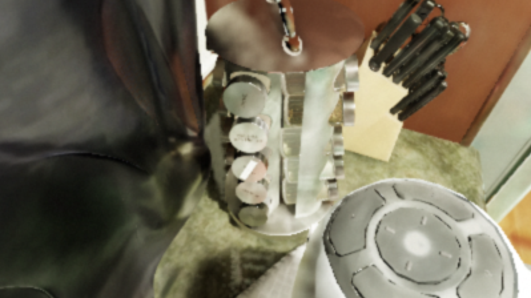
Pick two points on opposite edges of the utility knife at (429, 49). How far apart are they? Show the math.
True span ≈ 12.1 cm
Endpoints: (393, 82), (453, 28)
Span in the image = √((453 − 393)² + (82 − 28)²) = 81 px
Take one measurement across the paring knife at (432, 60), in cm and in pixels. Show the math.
True span ≈ 12.0 cm
Endpoints: (403, 87), (463, 33)
Span in the image = √((463 − 403)² + (87 − 33)²) = 81 px
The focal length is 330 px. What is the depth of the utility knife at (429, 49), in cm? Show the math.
Depth = focal length × true span ÷ span in the image = 330 × 12.1 ÷ 81 = 49.3 cm
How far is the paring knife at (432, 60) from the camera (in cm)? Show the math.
Depth = focal length × true span ÷ span in the image = 330 × 12.0 ÷ 81 = 48.9 cm
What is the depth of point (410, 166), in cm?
66.4
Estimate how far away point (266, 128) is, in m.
0.377
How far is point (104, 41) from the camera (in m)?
0.428
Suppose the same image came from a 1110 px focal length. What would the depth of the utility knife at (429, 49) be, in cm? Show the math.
Depth = focal length × true span ÷ span in the image = 1110 × 12.1 ÷ 81 = 165.8 cm
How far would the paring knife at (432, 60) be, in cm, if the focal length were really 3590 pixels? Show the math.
Depth = focal length × true span ÷ span in the image = 3590 × 12.0 ÷ 81 = 531.9 cm
